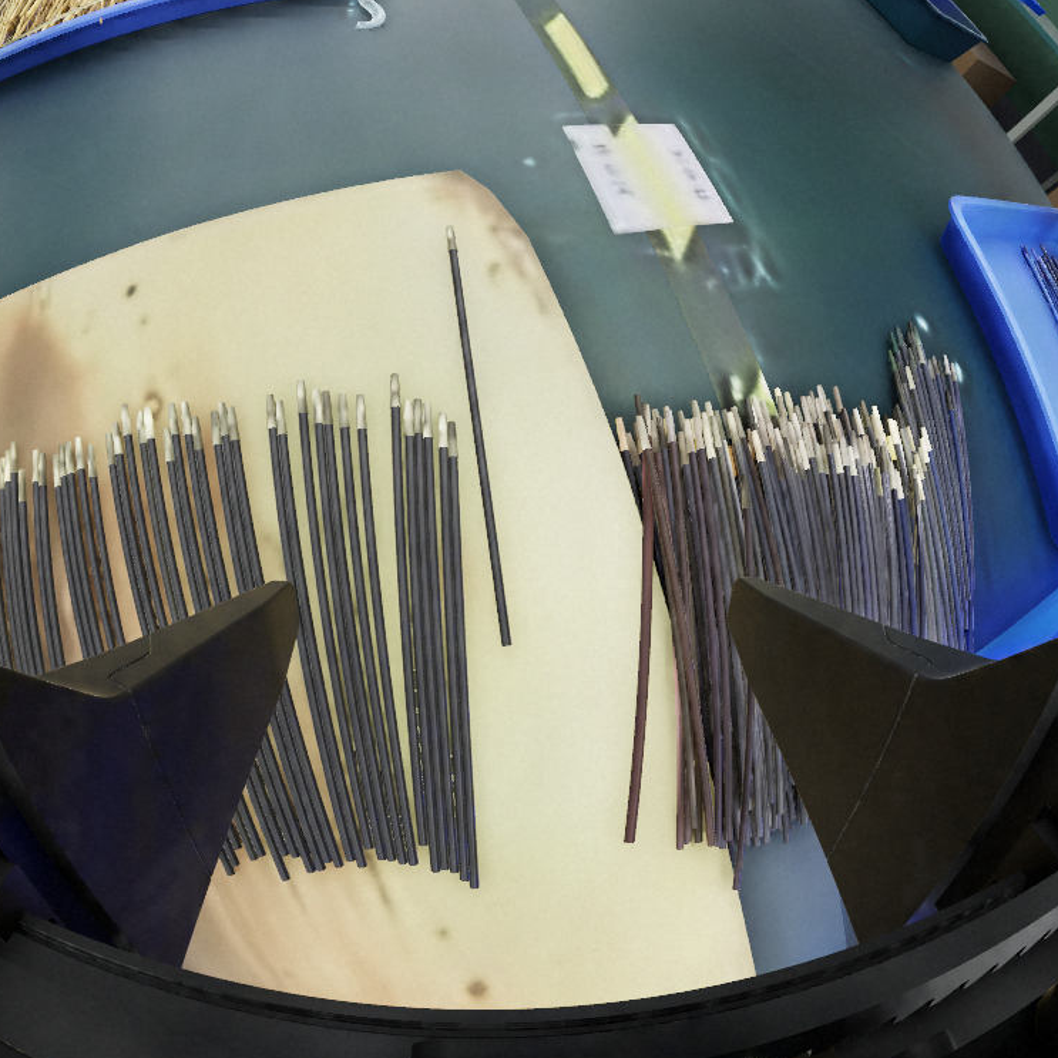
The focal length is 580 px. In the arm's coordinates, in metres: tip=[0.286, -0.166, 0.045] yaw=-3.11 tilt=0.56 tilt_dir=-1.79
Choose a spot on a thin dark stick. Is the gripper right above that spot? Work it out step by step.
Thin dark stick: pixel (462, 313)
Where the gripper would land: (481, 614)
Offset right in the picture ~ -0.006 m
Offset up in the picture ~ 0.088 m
Picture right, in the arm's axes = (cos(yaw), sin(yaw)) = (cos(-3.11), sin(-3.11)) = (-1.000, -0.032)
Picture up, in the arm's axes = (-sin(yaw), cos(yaw)) = (0.032, -1.000)
Move = offset right * picture right + offset up * picture up = -0.006 * (-1.000, -0.032) + 0.088 * (0.032, -1.000) = (0.009, -0.088) m
New position = tip + move = (0.286, -0.166) + (0.009, -0.088) = (0.295, -0.254) m
Length of the move = sqrt(0.009**2 + (-0.088)**2) = 0.088 m
Lined up (within 0.02 m)? 0.088 >= 0.02, so no
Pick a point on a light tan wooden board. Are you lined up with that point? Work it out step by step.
Light tan wooden board: pixel (63, 355)
Where the gripper would land: (481, 614)
Offset right in the picture ~ -0.140 m
Offset up in the picture ~ 0.075 m
Picture right, in the arm's axes = (cos(yaw), sin(yaw)) = (cos(-3.11), sin(-3.11)) = (-1.000, -0.032)
Picture up, in the arm's axes = (-sin(yaw), cos(yaw)) = (0.032, -1.000)
Move = offset right * picture right + offset up * picture up = -0.140 * (-1.000, -0.032) + 0.075 * (0.032, -1.000) = (0.142, -0.071) m
New position = tip + move = (0.286, -0.166) + (0.142, -0.071) = (0.428, -0.237) m
Length of the move = sqrt(0.142**2 + (-0.071)**2) = 0.159 m
Lined up (within 0.02 m)? 0.159 >= 0.02, so no
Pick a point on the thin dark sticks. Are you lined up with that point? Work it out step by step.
Thin dark sticks: pixel (658, 506)
Where the gripper would land: (481, 614)
Offset right in the picture ~ 0.050 m
Offset up in the picture ~ 0.029 m
Picture right, in the arm's axes = (cos(yaw), sin(yaw)) = (cos(-3.11), sin(-3.11)) = (-1.000, -0.032)
Picture up, in the arm's axes = (-sin(yaw), cos(yaw)) = (0.032, -1.000)
Move = offset right * picture right + offset up * picture up = 0.050 * (-1.000, -0.032) + 0.029 * (0.032, -1.000) = (-0.049, -0.031) m
New position = tip + move = (0.286, -0.166) + (-0.049, -0.031) = (0.237, -0.197) m
Length of the move = sqrt((-0.049)**2 + (-0.031)**2) = 0.058 m
Lined up (within 0.02 m)? 0.058 >= 0.02, so no
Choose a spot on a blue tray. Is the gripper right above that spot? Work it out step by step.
Blue tray: pixel (1053, 417)
Where the gripper would land: (481, 614)
Offset right in the picture ~ 0.302 m
Offset up in the picture ~ 0.077 m
Picture right, in the arm's axes = (cos(yaw), sin(yaw)) = (cos(-3.11), sin(-3.11)) = (-1.000, -0.032)
Picture up, in the arm's axes = (-sin(yaw), cos(yaw)) = (0.032, -1.000)
Move = offset right * picture right + offset up * picture up = 0.302 * (-1.000, -0.032) + 0.077 * (0.032, -1.000) = (-0.300, -0.087) m
New position = tip + move = (0.286, -0.166) + (-0.300, -0.087) = (-0.014, -0.253) m
Length of the move = sqrt((-0.300)**2 + (-0.087)**2) = 0.312 m
Lined up (within 0.02 m)? 0.312 >= 0.02, so no
